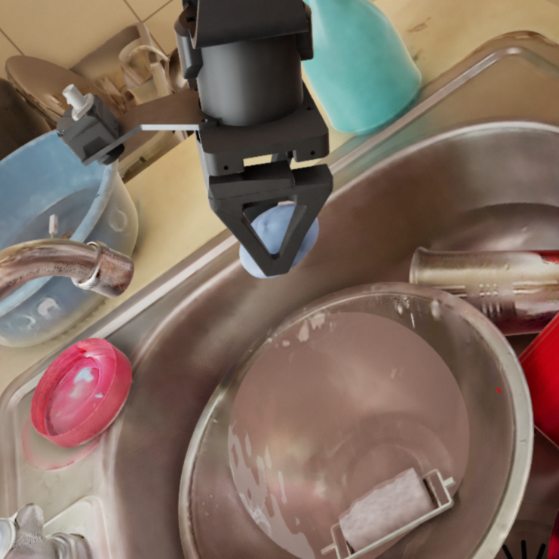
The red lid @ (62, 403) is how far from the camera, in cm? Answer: 59.3
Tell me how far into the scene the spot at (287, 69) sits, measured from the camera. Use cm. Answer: 37.1
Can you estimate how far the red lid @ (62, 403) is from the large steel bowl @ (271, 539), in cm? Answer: 20.1
